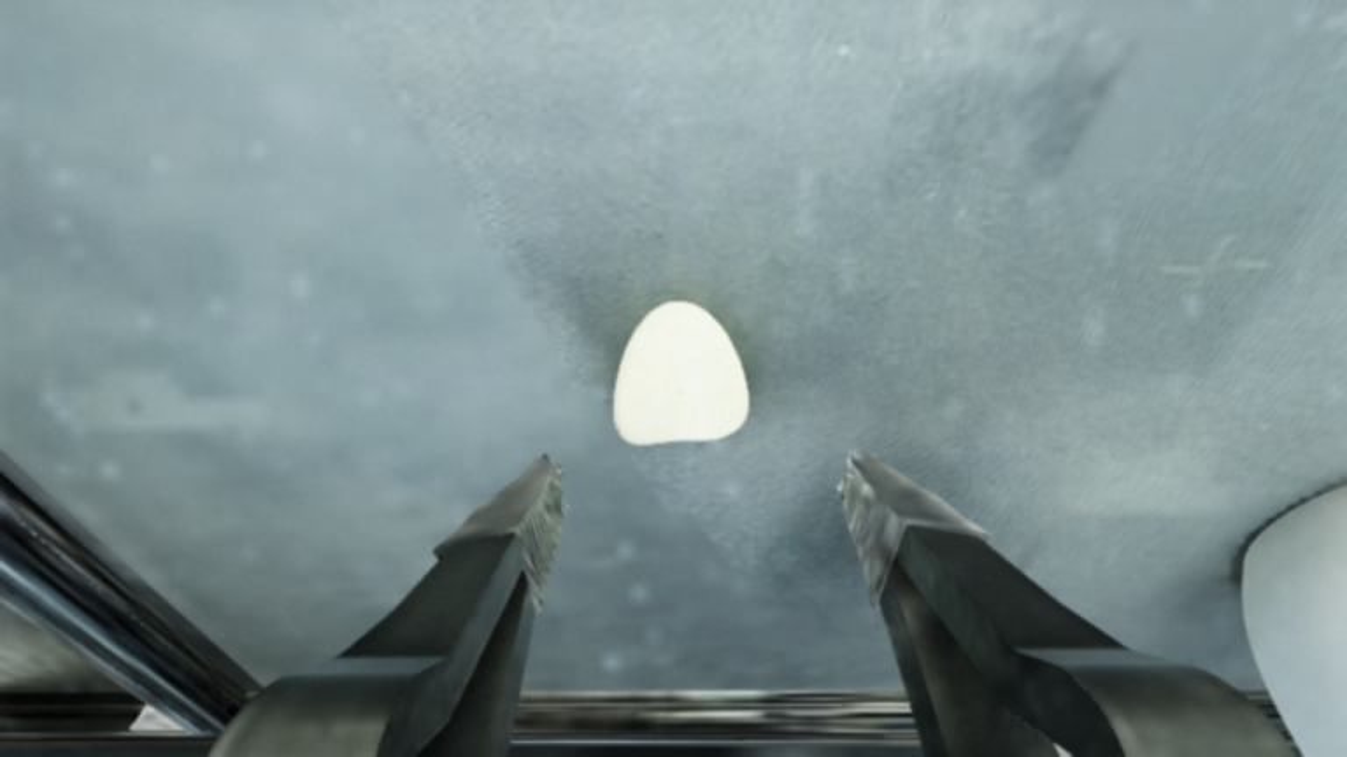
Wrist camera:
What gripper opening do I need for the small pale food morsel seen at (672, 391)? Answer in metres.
0.032 m
